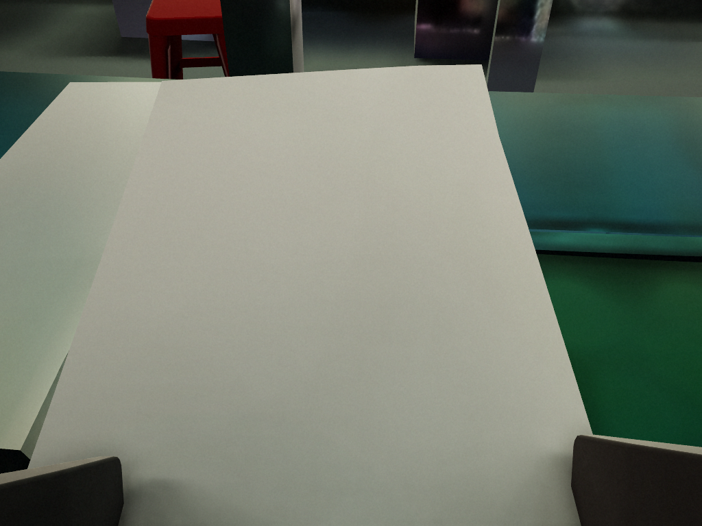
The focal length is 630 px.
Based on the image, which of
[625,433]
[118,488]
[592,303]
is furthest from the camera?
[592,303]

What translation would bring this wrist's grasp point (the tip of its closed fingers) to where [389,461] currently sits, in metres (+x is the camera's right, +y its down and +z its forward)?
(0.006, -0.003, 0.002)

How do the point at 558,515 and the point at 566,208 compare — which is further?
the point at 566,208

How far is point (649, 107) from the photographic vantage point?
3.002 ft

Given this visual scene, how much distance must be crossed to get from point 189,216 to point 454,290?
2.18 inches

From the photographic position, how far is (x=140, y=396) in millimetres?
99

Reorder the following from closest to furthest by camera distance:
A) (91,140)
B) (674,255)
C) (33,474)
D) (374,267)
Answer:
(33,474)
(374,267)
(91,140)
(674,255)

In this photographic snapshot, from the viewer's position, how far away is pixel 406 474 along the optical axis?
0.089 m

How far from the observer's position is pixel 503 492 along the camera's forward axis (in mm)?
86

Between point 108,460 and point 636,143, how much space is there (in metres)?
0.884

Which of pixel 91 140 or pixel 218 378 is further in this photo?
pixel 91 140

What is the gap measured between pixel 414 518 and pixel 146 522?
36 mm

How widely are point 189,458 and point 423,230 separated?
2.34 inches

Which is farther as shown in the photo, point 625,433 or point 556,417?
point 625,433

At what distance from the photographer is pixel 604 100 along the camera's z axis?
3.052 feet

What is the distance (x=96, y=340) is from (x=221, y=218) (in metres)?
0.034

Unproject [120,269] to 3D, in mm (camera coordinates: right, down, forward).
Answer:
(-43, 1, 118)

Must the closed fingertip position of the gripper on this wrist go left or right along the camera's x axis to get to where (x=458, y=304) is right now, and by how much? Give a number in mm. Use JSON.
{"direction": "right", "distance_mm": 19}

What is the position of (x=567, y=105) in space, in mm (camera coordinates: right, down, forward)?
(315, -228, 918)

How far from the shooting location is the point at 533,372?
100 millimetres

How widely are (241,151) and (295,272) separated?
0.133 feet

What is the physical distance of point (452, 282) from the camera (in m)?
0.113

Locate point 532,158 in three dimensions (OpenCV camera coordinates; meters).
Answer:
(0.234, -0.135, 0.816)

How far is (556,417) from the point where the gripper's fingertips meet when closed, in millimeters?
33

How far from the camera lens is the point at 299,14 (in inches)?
21.81

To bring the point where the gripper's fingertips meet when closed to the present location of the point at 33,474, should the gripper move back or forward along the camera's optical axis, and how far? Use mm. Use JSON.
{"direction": "back", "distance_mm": 23}

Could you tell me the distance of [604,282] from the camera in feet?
2.164
